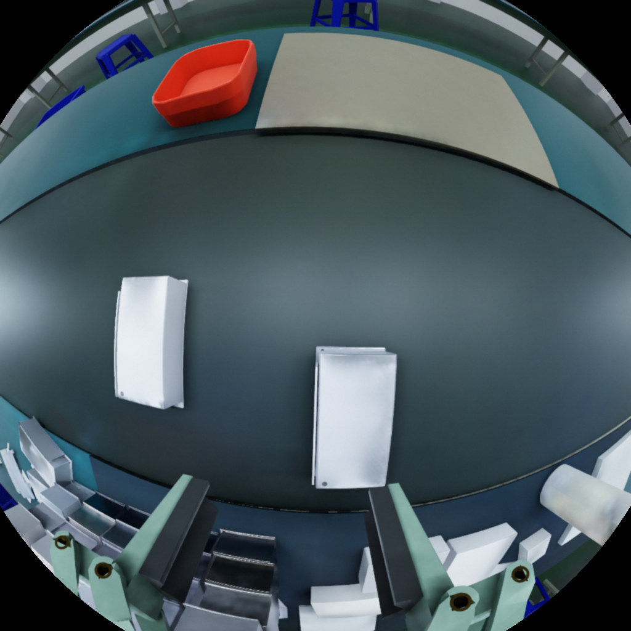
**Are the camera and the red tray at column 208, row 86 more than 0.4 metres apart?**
No.

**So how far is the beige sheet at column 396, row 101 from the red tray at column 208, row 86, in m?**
0.22

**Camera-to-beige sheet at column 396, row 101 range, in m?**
0.20

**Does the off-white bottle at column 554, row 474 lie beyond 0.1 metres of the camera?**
Yes.

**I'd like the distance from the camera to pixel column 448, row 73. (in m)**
0.21

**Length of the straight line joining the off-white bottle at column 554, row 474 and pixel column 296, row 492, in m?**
0.30

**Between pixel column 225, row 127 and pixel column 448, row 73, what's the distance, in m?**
0.32

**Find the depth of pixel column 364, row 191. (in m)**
0.20

